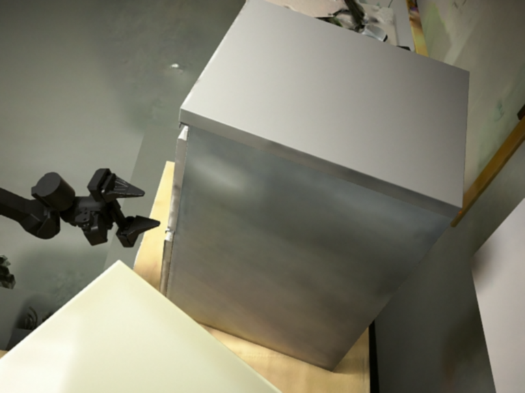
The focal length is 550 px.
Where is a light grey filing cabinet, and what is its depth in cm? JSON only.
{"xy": [342, 119], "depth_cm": 91.6}
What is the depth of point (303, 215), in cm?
95.9
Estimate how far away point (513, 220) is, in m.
0.935
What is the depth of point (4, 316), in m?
2.179
